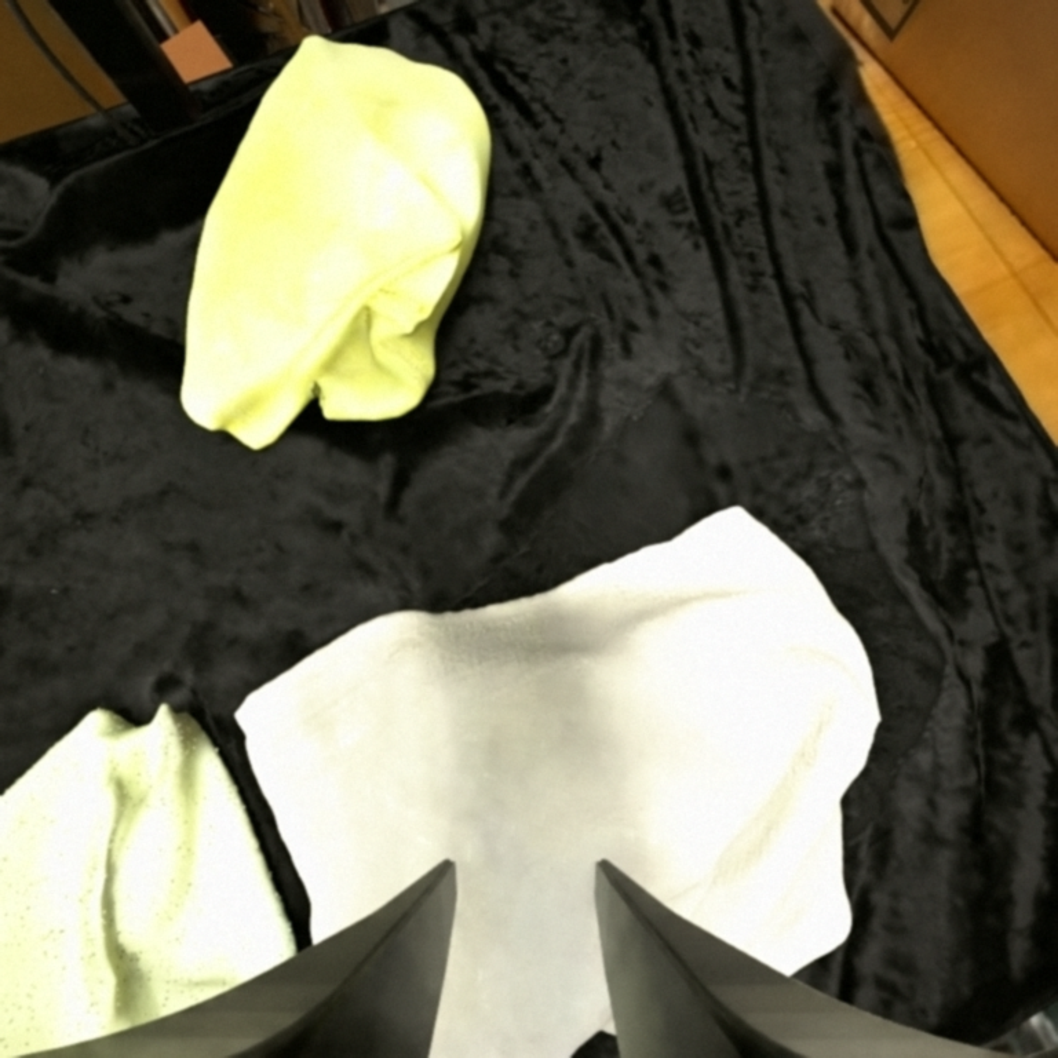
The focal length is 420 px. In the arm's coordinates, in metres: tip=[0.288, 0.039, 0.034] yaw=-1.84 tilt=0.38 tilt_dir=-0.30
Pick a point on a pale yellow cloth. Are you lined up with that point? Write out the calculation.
Pale yellow cloth: at (407, 149)
Spot straight below the gripper: (525, 763)
Offset right in the image ≈ -0.054 m
Offset up in the image ≈ 0.272 m
Image right, in the arm's axes = (cos(yaw), sin(yaw)) = (cos(-1.84), sin(-1.84)) = (-0.266, -0.964)
Image up, in the arm's axes = (-sin(yaw), cos(yaw)) = (0.964, -0.266)
Move = offset right × image right + offset up × image up = -0.054 × (-0.266, -0.964) + 0.272 × (0.964, -0.266) = (0.277, -0.020) m
Target = tip + move = (0.288, 0.039) + (0.277, -0.020) = (0.565, 0.019) m
Distance to move = √(0.277² + (-0.020)²) = 0.278 m
Lined up (within 0.02 m)? 0.278 ≥ 0.02, so no
